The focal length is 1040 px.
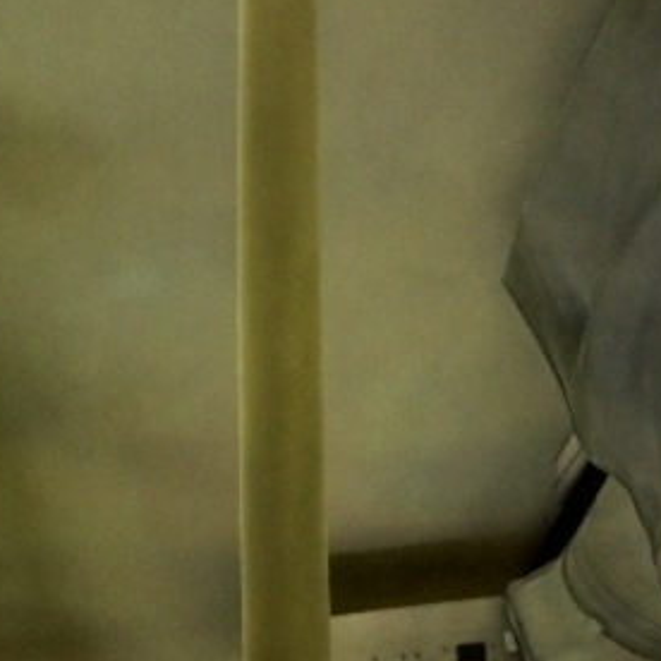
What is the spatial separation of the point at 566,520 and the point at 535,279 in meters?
0.435

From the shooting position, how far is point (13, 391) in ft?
2.423

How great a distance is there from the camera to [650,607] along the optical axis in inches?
30.80

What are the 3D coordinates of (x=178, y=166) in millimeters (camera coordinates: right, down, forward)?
(-86, -90, 602)

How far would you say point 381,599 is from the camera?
1117 mm

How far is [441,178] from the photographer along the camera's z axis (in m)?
0.639

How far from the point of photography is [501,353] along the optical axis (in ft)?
2.577

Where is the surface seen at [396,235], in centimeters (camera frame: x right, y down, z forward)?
(4.0, -5.7, 67.1)

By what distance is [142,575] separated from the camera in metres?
0.996

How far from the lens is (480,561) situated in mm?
1070

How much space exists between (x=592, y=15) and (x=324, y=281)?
0.739ft

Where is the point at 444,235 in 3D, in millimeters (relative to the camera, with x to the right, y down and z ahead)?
(71, -57, 678)

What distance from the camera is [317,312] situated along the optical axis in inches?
3.18

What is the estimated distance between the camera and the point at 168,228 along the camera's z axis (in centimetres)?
63.8
